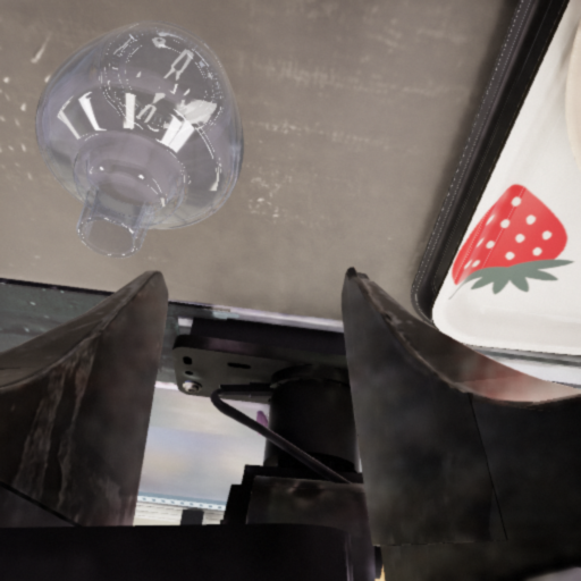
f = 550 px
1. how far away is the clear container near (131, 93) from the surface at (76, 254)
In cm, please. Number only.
18.4
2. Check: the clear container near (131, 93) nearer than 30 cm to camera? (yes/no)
yes
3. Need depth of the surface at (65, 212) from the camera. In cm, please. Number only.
30.6
